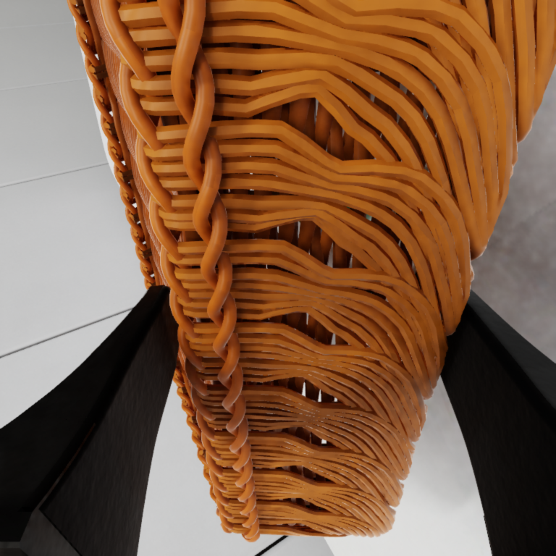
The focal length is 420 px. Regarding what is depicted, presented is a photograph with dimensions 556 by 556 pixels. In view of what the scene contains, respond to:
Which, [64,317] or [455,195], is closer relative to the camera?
[455,195]

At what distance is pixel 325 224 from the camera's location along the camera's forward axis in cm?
8.2

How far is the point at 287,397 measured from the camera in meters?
0.116

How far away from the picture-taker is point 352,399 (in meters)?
0.119

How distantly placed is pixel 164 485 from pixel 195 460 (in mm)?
46

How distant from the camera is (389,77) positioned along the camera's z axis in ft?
0.223

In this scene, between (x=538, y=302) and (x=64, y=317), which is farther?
(x=64, y=317)

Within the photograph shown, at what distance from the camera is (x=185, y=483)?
1.685ft

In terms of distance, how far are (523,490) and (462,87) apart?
7.6cm

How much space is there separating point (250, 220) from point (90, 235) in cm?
76.5

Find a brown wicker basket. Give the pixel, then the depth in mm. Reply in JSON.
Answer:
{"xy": [161, 87], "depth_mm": 65}

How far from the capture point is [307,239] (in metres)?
0.088

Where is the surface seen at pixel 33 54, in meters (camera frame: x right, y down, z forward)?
(-0.701, -0.641, 1.193)

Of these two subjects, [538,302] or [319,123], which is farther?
[538,302]

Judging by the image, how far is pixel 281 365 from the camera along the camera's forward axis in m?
0.108

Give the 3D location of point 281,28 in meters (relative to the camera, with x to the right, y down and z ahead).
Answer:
(0.001, -0.036, 0.061)

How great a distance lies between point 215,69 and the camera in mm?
66

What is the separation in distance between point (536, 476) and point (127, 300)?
670 millimetres
